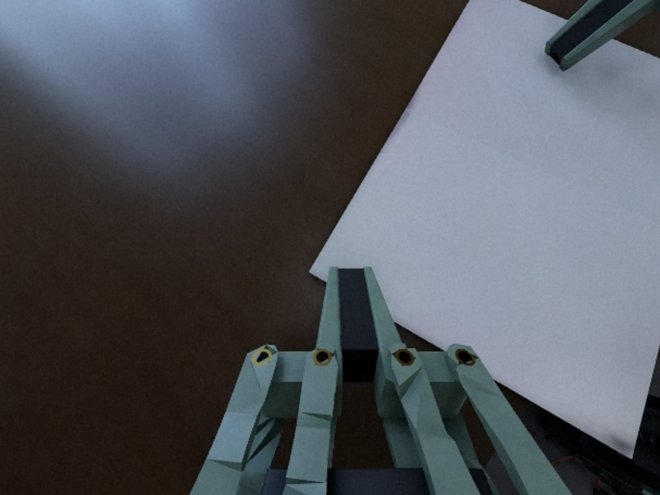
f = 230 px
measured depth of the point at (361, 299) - 10.6 cm
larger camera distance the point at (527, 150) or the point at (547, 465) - the point at (527, 150)
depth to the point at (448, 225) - 16.5 cm
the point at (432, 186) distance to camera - 17.2 cm
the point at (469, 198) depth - 16.9 cm
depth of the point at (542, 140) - 17.8 cm
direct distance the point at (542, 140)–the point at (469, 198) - 7.8 cm
